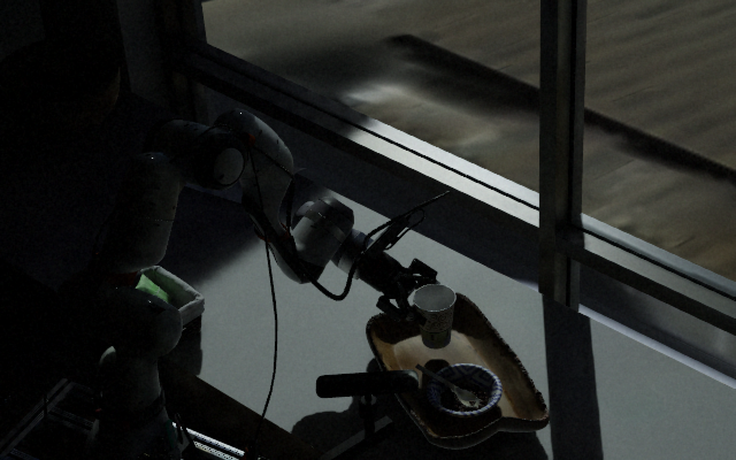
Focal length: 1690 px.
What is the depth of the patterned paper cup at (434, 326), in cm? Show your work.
True size ≈ 13.3 cm
Endpoints: (434, 284), (434, 349)
Size in pixels = 349 - 284 = 65 px
Distance = focal length × true size / size in pixels = 1690 × 13.3 / 65 = 345.8 cm
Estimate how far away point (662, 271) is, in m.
3.622
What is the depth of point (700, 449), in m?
3.285
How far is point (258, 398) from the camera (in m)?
3.466
